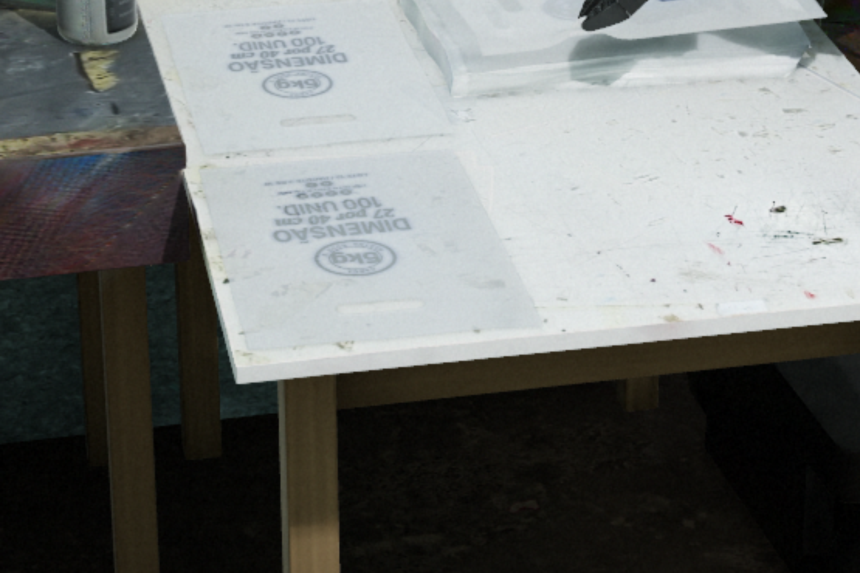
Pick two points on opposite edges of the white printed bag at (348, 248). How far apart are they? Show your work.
Real size ≈ 27.7 cm
Endpoints: (221, 259), (498, 237)
Size in pixels = √((498 - 221)² + (259 - 237)²) = 278 px
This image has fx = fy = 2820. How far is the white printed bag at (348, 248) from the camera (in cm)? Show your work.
Distance from the camera = focal length · real size / size in pixels = 2820 · 27.7 / 278 = 281.0 cm
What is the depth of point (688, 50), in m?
3.221
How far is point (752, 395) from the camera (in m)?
3.640
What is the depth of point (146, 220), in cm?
297.9
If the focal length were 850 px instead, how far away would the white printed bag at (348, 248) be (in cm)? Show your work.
Distance from the camera = focal length · real size / size in pixels = 850 · 27.7 / 278 = 84.7 cm
